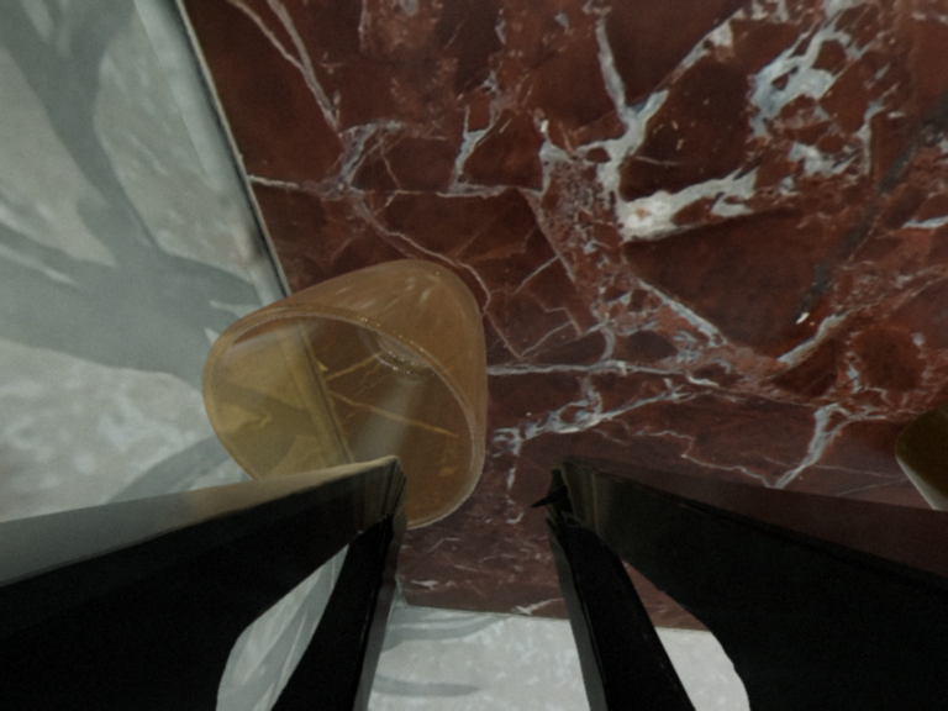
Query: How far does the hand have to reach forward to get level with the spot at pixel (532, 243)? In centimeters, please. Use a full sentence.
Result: The approach depth from the fingertips to the spot at pixel (532, 243) is about 8.5 centimeters.
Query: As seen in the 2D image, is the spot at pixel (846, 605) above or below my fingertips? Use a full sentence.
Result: In the 2D image, the spot at pixel (846, 605) is below the fingertips.
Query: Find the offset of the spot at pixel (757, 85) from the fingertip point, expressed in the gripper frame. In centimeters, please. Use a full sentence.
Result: Seen from the gripper's frame, the fingertips reach the spot at pixel (757, 85) by moving 9.8 centimeters right, 11.7 centimeters up and 5.8 centimeters forward.
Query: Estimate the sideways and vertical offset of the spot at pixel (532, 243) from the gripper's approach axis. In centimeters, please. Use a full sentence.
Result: The in-plane displacement from the gripper axis to the spot at pixel (532, 243) amounts to 2.6 centimeters right and 6.9 centimeters up.
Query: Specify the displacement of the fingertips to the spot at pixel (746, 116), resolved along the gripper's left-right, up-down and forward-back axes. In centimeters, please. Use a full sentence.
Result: Relative to the gripper's fingertips, the spot at pixel (746, 116) is positioned 9.8 centimeters right, 10.9 centimeters up and 6.1 centimeters forward.
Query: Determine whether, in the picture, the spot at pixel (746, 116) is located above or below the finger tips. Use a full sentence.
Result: In the picture, the spot at pixel (746, 116) is above the finger tips.
